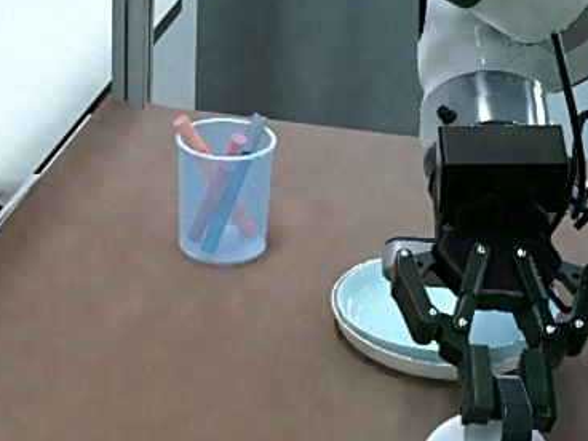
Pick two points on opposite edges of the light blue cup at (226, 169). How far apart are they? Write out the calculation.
True size ≈ 14.1 cm
Endpoints: (226, 118), (226, 265)
Apparent size = 265 - 118 = 147 px
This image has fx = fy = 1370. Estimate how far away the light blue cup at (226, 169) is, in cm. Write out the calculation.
Depth = focal length · true size / apparent size = 1370 · 14.1 / 147 = 131.4 cm
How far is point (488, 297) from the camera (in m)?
0.870
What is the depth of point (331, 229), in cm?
133.8
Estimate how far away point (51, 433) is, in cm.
104.0
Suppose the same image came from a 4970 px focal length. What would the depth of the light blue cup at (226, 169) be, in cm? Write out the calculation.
Depth = focal length · true size / apparent size = 4970 · 14.1 / 147 = 476.7 cm
